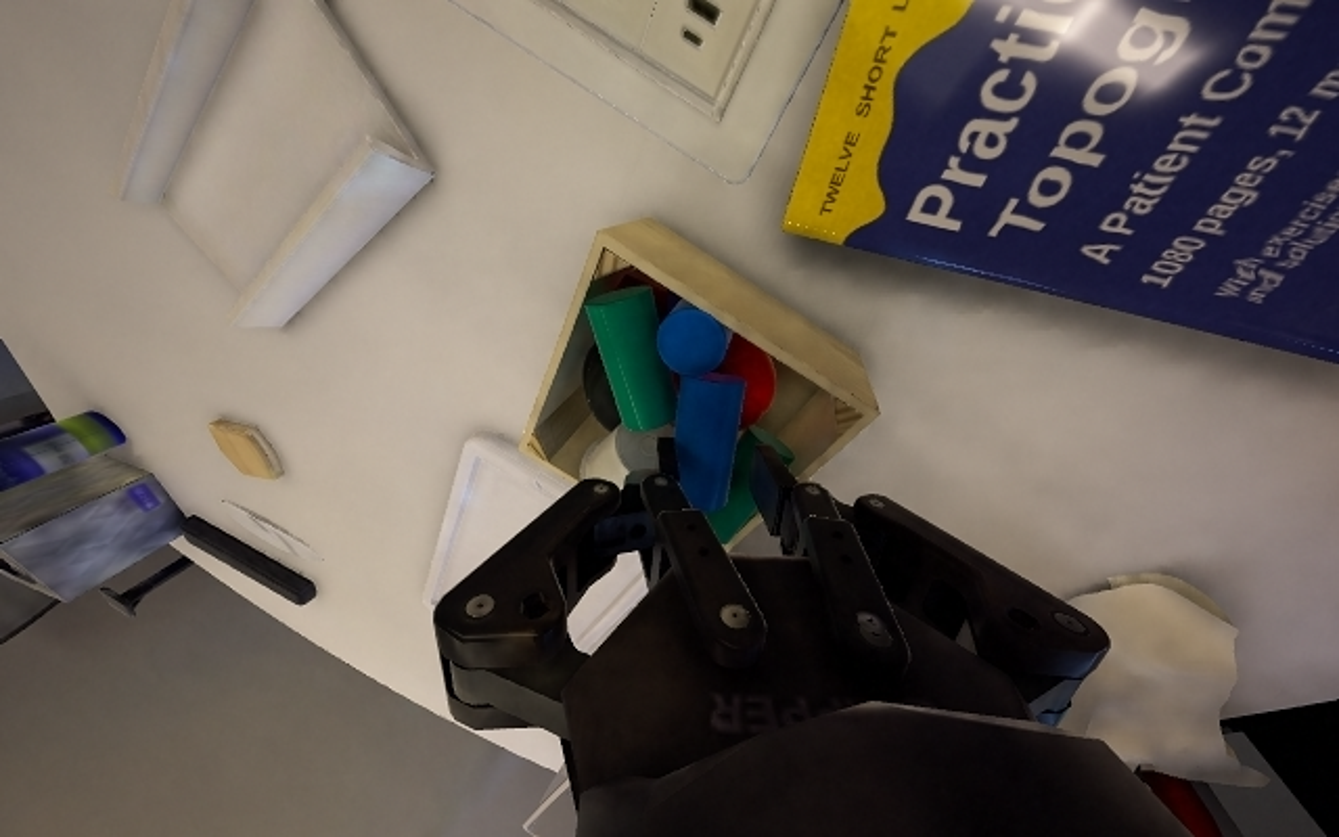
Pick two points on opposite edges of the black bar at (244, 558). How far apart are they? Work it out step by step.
Actual span ≈ 20.9 cm
Edge pixels: (182, 523), (313, 598)
Span in pixels = √((313 − 182)² + (598 − 523)²) = 151 px
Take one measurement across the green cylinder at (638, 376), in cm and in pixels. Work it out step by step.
Actual span ≈ 6.2 cm
Edge pixels: (617, 291), (651, 428)
Span in pixels = √((651 − 617)² + (428 − 291)²) = 141 px
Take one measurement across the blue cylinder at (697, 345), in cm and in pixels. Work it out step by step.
Actual span ≈ 2.9 cm
Edge pixels: (661, 323), (721, 360)
Span in pixels = √((721 − 661)² + (360 − 323)²) = 70 px
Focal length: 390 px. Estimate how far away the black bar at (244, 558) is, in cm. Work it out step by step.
Depth = focal length × actual span / span in pixels = 390 × 20.9 / 151 = 54.0 cm
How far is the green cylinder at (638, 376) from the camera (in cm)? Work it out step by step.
Depth = focal length × actual span / span in pixels = 390 × 6.2 / 141 = 17.1 cm
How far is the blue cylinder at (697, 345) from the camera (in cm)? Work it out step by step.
Depth = focal length × actual span / span in pixels = 390 × 2.9 / 70 = 16.2 cm
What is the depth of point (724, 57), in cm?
16.2
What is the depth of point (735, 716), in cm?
6.1
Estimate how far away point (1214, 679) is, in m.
0.210
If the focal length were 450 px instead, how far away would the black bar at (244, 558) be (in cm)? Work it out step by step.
Depth = focal length × actual span / span in pixels = 450 × 20.9 / 151 = 62.3 cm
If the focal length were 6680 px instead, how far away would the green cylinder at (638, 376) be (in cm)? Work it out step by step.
Depth = focal length × actual span / span in pixels = 6680 × 6.2 / 141 = 293.7 cm
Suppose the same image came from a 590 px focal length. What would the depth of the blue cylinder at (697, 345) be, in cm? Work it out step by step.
Depth = focal length × actual span / span in pixels = 590 × 2.9 / 70 = 24.4 cm
